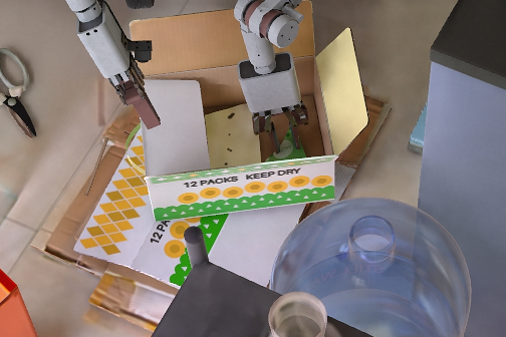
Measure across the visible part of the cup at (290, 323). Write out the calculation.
True size ≈ 7.1 cm
Edges: (269, 323), (326, 323)
Size in pixels = 326 - 269 = 57 px
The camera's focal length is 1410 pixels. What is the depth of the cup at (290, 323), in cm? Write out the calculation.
Distance from the camera = focal length * true size / size in pixels = 1410 * 7.1 / 57 = 175.6 cm
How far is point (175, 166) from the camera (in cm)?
219.7
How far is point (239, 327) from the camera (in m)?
1.772
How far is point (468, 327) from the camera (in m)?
2.171
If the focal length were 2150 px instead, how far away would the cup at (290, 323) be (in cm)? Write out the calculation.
Distance from the camera = focal length * true size / size in pixels = 2150 * 7.1 / 57 = 267.8 cm
